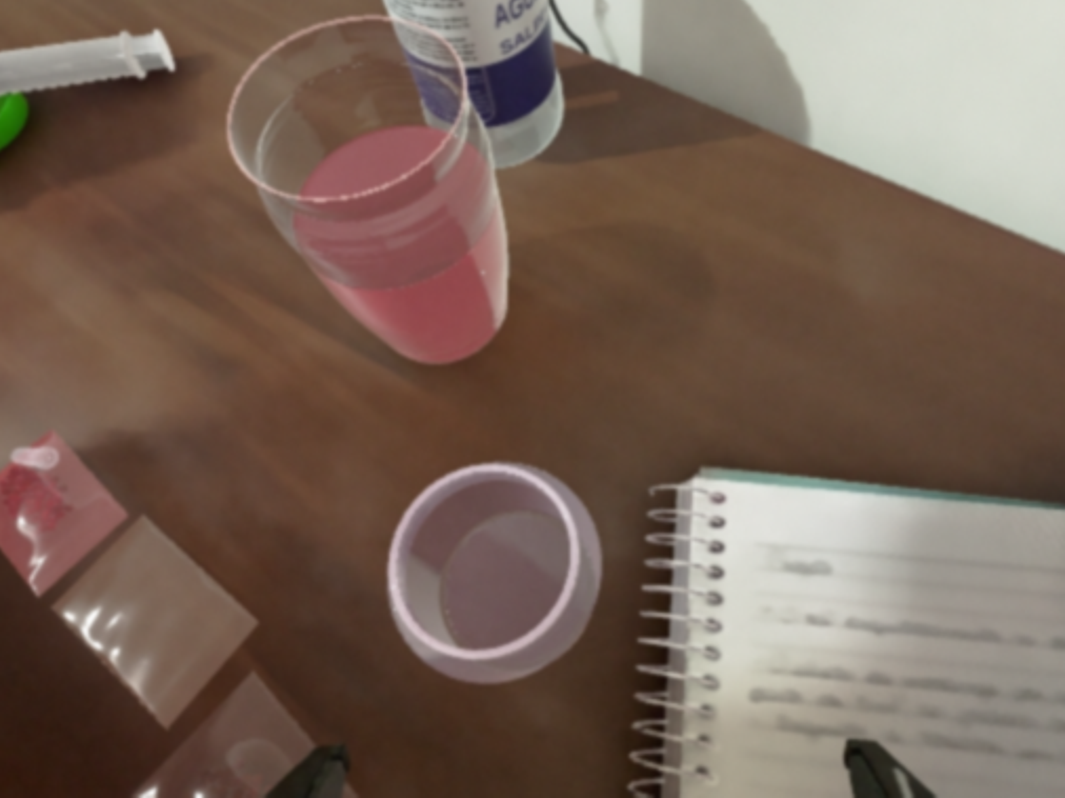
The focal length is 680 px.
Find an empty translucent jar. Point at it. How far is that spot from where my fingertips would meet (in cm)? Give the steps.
Where the fingertips would meet: at (599, 752), depth ≈ 11.5 cm
Empty translucent jar: at (455, 565), depth ≈ 24.5 cm
Ahead = object depth - fingertip depth = 24.5 - 11.5 = 13.0 cm
Right of the fingertips ≈ -5.2 cm
Down from the fingertips ≈ 0.4 cm
Distance = sqrt(ahead^2 + right^2 + down^2) = sqrt(13.0^2 + (-5.2)^2 + 0.4^2) = 14.0 cm
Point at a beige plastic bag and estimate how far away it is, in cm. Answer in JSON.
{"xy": [114, 609], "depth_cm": 24.4}
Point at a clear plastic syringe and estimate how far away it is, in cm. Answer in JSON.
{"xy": [108, 62], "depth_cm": 34.6}
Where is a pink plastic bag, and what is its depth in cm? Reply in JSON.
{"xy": [55, 512], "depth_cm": 25.8}
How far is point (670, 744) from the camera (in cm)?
21.6
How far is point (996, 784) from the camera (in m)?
0.191
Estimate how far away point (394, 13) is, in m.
0.259
